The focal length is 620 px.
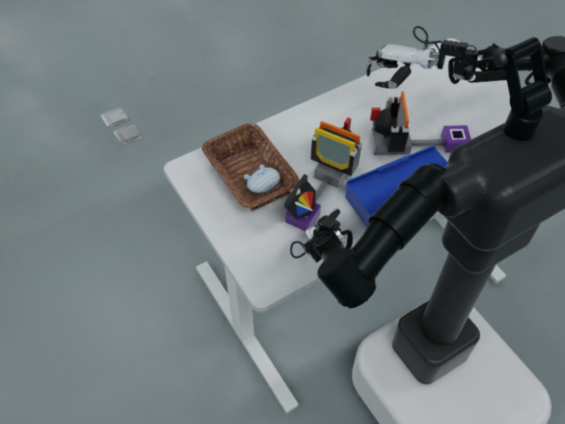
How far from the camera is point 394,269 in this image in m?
2.63

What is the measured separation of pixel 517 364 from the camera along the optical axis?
2119 millimetres

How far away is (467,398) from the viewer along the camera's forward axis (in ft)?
6.72

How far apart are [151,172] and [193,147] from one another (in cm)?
24.7

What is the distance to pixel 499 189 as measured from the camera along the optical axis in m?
1.23

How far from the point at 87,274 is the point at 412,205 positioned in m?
1.78

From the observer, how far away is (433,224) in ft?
9.09

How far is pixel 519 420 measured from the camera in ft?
6.58

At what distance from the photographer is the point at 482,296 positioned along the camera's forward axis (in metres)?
2.56

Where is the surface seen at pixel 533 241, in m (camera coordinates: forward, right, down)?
(2.717, 1.098, 0.130)

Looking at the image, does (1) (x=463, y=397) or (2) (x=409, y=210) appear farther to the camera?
(1) (x=463, y=397)

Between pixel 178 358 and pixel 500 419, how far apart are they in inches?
46.31

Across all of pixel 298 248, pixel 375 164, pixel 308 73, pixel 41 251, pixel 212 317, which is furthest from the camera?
pixel 308 73

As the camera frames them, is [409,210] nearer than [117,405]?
Yes

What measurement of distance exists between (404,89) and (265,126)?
20.01 inches

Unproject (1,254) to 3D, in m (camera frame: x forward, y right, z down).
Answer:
(2.672, -1.210, 0.182)

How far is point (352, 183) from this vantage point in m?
1.81
